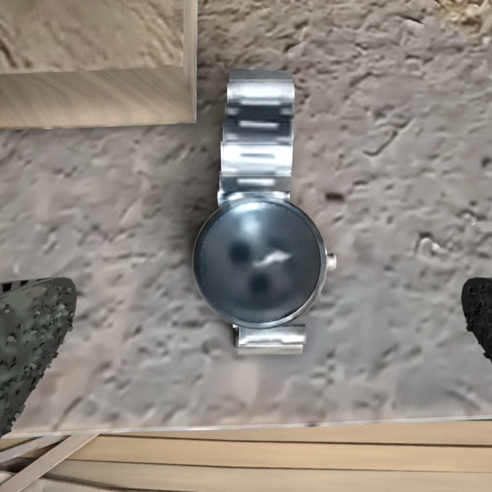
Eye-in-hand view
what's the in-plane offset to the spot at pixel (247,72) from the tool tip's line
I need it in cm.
0.4 cm to the left, 5.4 cm up.
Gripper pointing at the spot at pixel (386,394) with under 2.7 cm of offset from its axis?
No.
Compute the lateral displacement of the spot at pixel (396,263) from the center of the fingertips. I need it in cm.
5.0 cm to the right.
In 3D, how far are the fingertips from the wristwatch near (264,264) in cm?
2.4 cm.
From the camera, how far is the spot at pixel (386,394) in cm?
12.6 cm.
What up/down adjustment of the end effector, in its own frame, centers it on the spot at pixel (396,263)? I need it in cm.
1.0 cm down.
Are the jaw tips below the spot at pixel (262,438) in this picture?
No.
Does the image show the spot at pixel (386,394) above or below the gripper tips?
Below.
